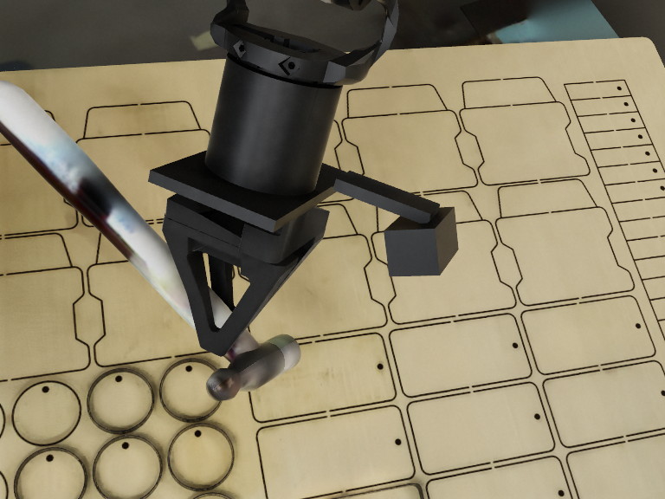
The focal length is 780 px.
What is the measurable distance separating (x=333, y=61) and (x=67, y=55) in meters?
1.591

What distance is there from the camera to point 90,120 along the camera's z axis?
60.6 centimetres

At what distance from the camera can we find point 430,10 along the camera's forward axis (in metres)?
2.028

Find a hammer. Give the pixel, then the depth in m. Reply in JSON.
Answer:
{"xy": [162, 270], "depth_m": 0.418}

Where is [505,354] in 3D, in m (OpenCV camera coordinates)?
(0.130, 0.079, 0.583)

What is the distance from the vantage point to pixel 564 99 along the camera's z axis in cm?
70.1

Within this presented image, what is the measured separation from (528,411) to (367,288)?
0.485 ft

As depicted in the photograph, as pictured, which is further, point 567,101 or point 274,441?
point 567,101

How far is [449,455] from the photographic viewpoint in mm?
542

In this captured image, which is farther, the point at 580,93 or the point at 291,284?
the point at 580,93

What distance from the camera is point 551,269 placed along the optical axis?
622mm

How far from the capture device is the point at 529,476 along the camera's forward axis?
54.6 cm

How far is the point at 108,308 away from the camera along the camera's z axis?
544mm

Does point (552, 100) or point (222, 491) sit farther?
point (552, 100)

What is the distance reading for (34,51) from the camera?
176.0 centimetres

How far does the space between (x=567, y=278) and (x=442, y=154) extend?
143 mm

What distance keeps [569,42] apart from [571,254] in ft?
0.742

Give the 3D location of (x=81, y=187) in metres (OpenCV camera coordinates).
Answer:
(-0.136, -0.034, 0.421)
